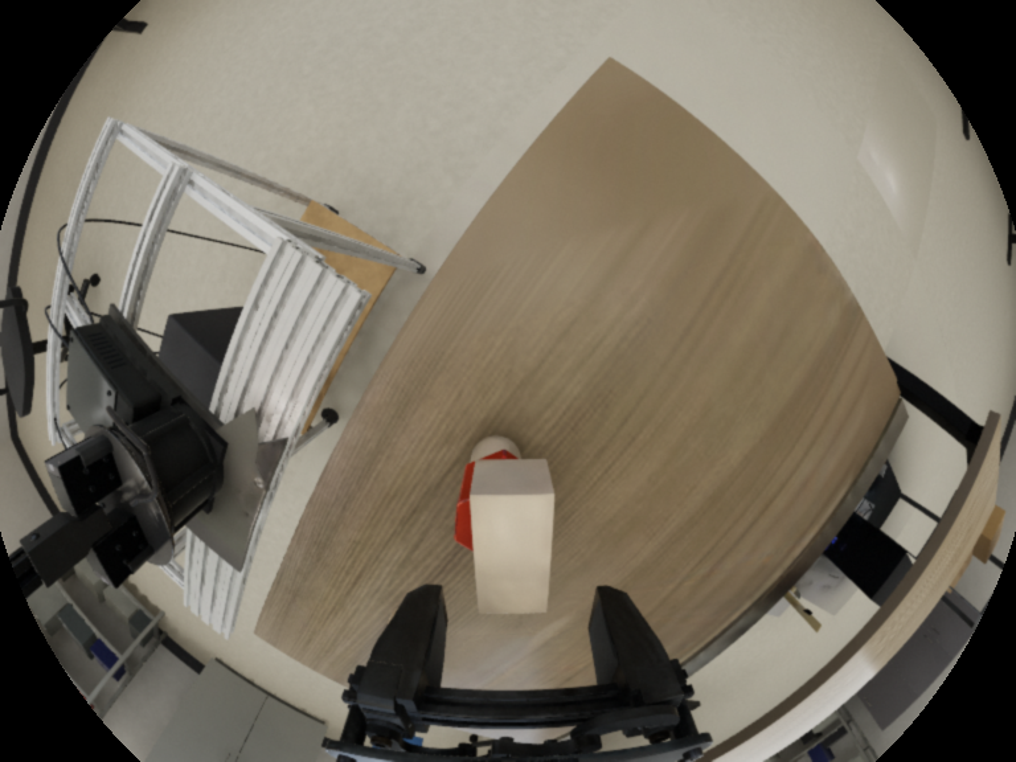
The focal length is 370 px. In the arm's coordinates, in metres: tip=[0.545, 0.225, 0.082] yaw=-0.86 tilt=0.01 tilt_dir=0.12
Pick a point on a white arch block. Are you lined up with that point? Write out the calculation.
White arch block: at (511, 494)
Going straight down, the gripper lands at: (516, 578)
Offset right in the image ~ -0.002 m
Offset up in the image ~ 0.040 m
Image right, in the arm's axes = (cos(yaw), sin(yaw)) = (cos(-0.86), sin(-0.86)) = (0.652, -0.758)
Image up, in the arm's axes = (-sin(yaw), cos(yaw)) = (0.758, 0.652)
Move = offset right * image right + offset up * image up = -0.002 * (0.652, -0.758) + 0.040 * (0.758, 0.652) = (0.029, 0.028) m
Target = tip + move = (0.545, 0.225) + (0.029, 0.028) = (0.574, 0.253) m
Length of the move = sqrt(0.029**2 + 0.028**2) = 0.040 m
Lined up (within 0.02 m)? 0.040 >= 0.02, so no
